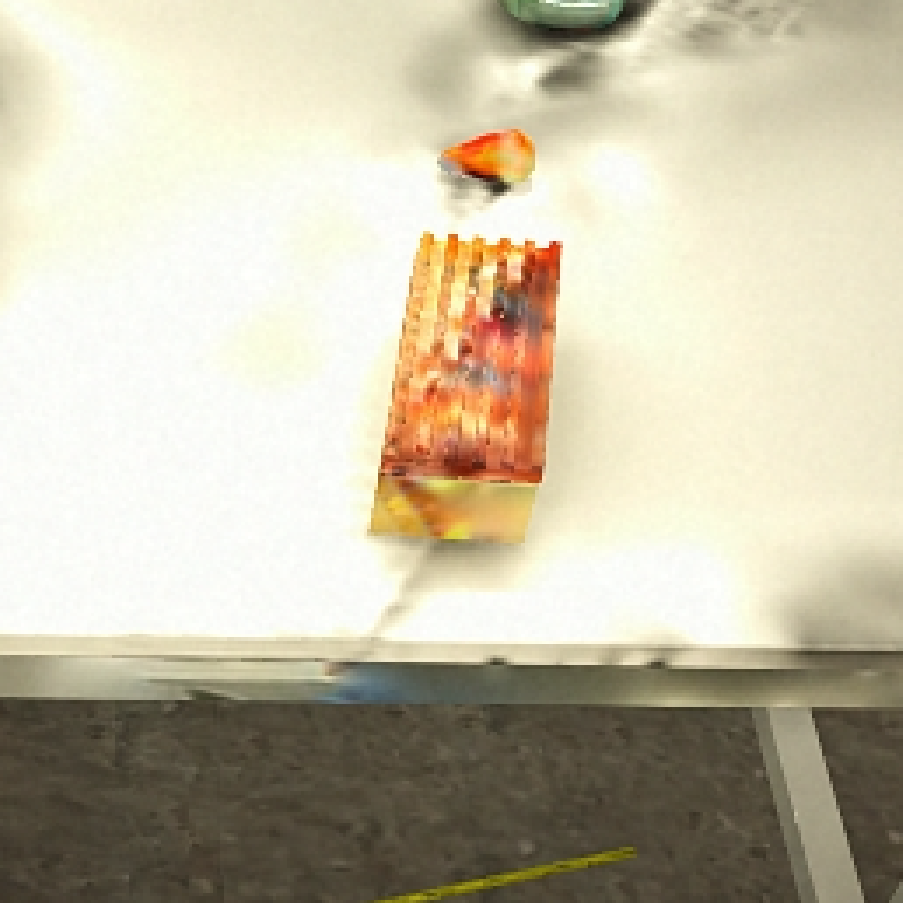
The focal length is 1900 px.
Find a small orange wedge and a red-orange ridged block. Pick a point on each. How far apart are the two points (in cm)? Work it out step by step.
Small orange wedge: pixel (516, 155), depth ≈ 145.3 cm
Red-orange ridged block: pixel (488, 313), depth ≈ 126.6 cm
Difference in the image plane ≈ 14.1 cm
Depth difference = 145.3 − 126.6 = 18.7 cm
Distance = √(difference in the image plane² + depth difference²) = √(14.1² + 18.7²) = 23.4 cm
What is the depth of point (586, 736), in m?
2.086
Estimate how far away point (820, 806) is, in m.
1.798
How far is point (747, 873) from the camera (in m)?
1.983
